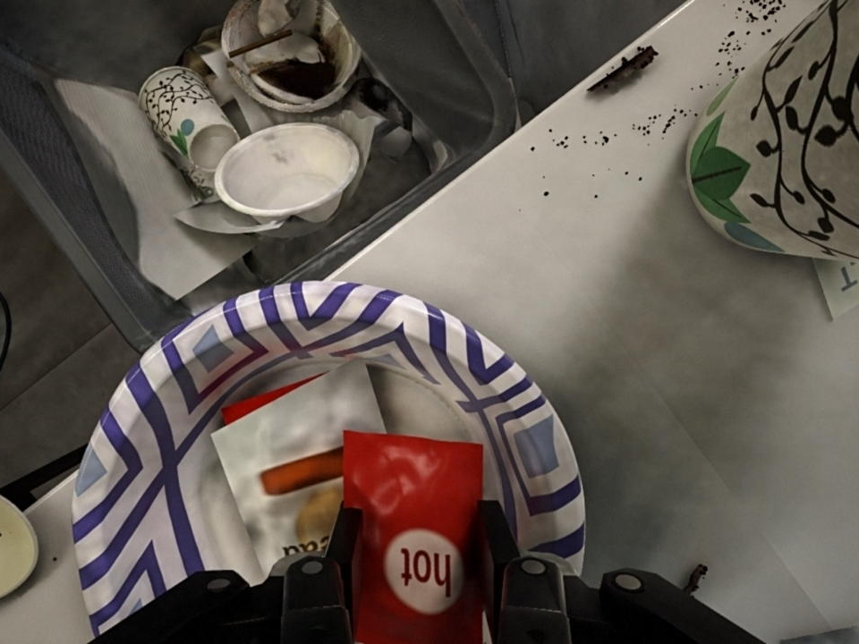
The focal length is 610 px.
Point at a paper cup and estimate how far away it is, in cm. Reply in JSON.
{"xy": [184, 115], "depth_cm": 66.2}
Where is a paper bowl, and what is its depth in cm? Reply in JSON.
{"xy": [259, 170], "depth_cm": 70.1}
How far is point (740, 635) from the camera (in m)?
0.11
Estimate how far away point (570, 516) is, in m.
0.17
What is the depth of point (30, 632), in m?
0.22
